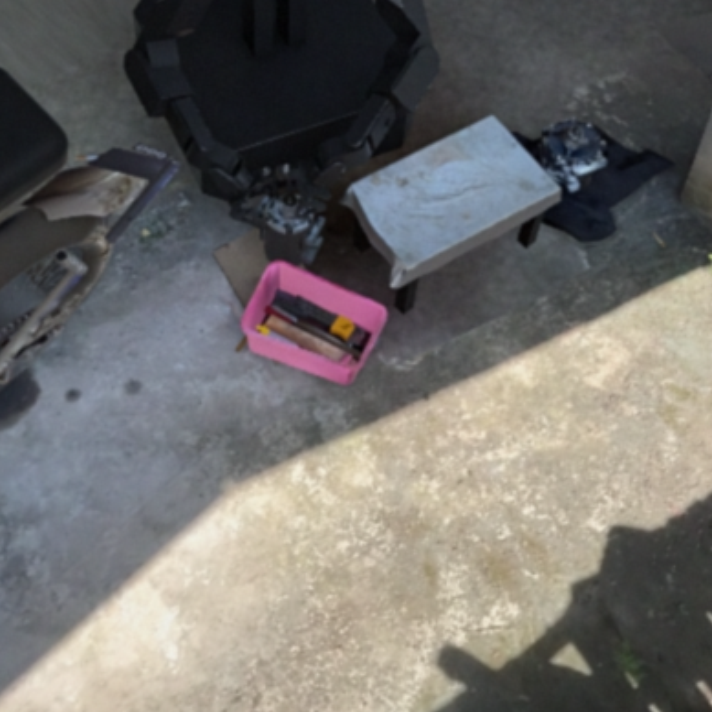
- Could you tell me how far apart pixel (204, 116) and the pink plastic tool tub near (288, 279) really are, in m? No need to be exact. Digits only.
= 0.5
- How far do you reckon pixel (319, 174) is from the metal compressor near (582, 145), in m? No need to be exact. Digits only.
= 0.7
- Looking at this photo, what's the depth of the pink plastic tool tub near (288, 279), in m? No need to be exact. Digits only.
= 3.0
